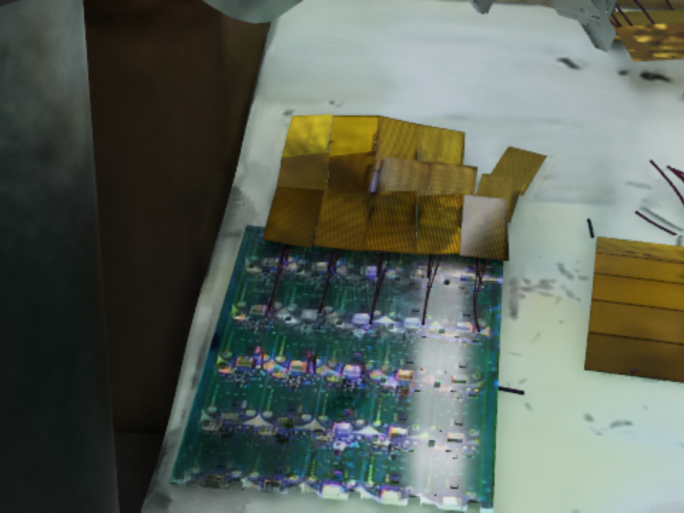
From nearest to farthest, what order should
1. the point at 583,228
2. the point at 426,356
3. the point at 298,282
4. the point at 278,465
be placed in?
the point at 278,465 → the point at 426,356 → the point at 298,282 → the point at 583,228

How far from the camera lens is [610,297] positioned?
0.803 meters

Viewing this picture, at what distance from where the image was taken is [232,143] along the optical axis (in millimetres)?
1213

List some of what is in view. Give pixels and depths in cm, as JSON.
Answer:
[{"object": "green circuit board", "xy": [287, 441], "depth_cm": 71.0}]

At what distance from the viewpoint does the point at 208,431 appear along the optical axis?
714 millimetres

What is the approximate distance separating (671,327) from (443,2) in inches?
16.49

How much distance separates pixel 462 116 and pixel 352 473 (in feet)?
1.158

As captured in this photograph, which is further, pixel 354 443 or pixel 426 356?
pixel 426 356

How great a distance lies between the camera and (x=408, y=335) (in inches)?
30.70

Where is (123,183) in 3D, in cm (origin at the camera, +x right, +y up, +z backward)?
(-17.3, 5.8, -123.5)

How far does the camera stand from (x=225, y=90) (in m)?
1.189

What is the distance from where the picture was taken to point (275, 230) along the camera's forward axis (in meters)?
0.849

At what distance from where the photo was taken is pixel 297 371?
2.471 ft

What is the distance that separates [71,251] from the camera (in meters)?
0.865

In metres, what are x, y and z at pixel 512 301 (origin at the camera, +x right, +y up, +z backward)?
(0.089, -0.023, -0.814)

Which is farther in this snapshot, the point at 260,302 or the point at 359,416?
the point at 260,302

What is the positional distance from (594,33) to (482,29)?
0.246 meters

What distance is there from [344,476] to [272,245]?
19.0 cm
